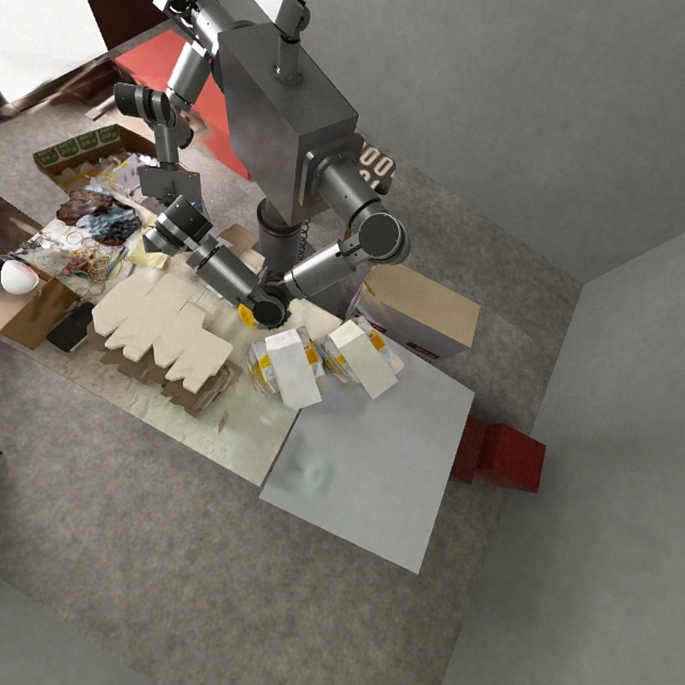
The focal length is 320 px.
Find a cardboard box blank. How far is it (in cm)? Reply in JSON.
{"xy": [145, 319], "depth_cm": 90.4}
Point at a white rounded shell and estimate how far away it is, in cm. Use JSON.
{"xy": [13, 276], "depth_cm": 85.8}
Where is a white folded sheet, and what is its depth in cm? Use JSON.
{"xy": [284, 364], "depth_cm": 99.3}
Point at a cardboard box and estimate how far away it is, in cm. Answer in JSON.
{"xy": [47, 160], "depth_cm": 141.8}
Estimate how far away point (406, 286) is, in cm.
122.4
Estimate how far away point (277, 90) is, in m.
0.689
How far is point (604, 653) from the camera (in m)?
1.144
